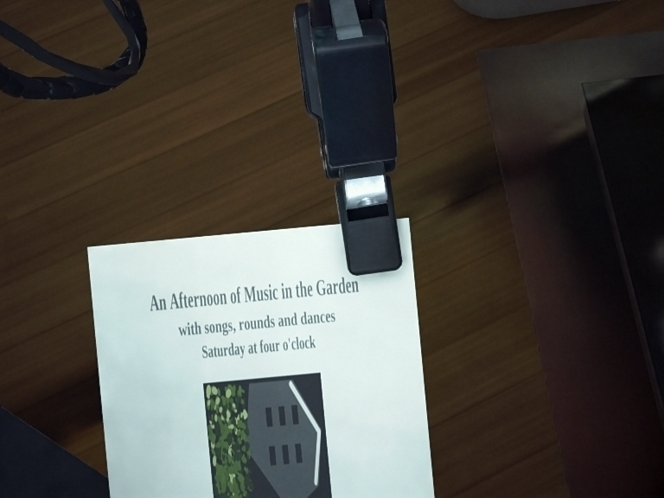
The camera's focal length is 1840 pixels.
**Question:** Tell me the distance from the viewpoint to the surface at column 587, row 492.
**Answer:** 131.7 centimeters.

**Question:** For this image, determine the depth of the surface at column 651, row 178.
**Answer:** 137.1 centimeters.

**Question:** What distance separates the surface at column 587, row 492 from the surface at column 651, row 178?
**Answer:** 24.0 centimeters.

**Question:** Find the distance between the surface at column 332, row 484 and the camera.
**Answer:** 72.7 centimeters.

